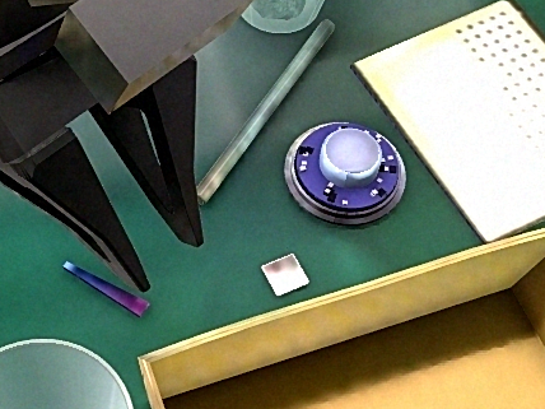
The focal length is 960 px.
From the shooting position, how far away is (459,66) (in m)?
0.54

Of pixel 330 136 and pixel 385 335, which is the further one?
pixel 330 136

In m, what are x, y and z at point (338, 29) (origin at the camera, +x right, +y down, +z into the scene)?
(0.038, -0.101, 0.553)

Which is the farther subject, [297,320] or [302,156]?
[302,156]

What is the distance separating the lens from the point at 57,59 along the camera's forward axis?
0.28 metres

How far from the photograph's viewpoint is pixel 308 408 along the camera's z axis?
0.43m

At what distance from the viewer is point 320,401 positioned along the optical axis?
0.43 m

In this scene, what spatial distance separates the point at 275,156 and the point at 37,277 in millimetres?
138

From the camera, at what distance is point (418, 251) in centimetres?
48.0

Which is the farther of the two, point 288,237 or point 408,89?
point 408,89

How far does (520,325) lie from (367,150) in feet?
0.36

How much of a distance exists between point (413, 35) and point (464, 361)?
0.20 m

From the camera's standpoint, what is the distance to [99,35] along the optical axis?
214mm

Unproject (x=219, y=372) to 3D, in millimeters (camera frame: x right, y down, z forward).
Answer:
(-23, 74, 422)

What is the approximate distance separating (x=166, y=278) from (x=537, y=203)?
0.19 meters

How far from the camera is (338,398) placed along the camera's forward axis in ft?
1.43

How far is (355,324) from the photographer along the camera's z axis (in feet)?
1.41
